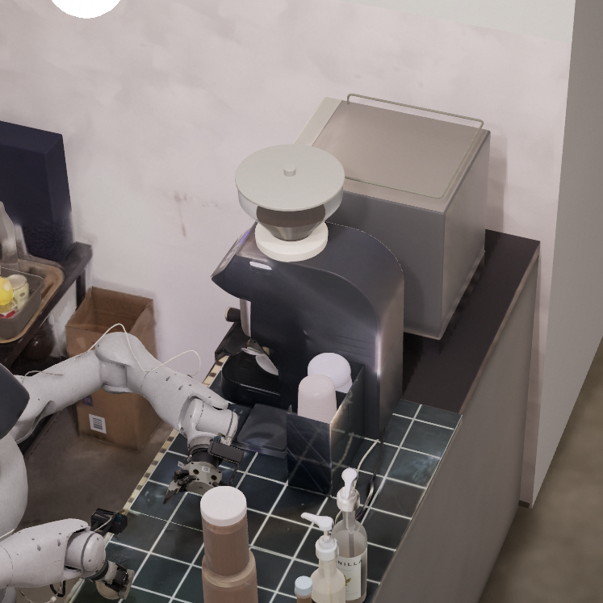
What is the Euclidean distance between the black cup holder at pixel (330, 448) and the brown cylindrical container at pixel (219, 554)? 0.48 meters
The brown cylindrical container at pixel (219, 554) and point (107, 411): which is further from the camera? point (107, 411)
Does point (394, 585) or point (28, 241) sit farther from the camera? point (28, 241)
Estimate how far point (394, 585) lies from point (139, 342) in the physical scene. 0.77 meters
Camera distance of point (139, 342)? 4.06 meters
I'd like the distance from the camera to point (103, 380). 4.04 meters
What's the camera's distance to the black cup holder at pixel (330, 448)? 3.99 meters
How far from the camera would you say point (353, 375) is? 4.12 meters
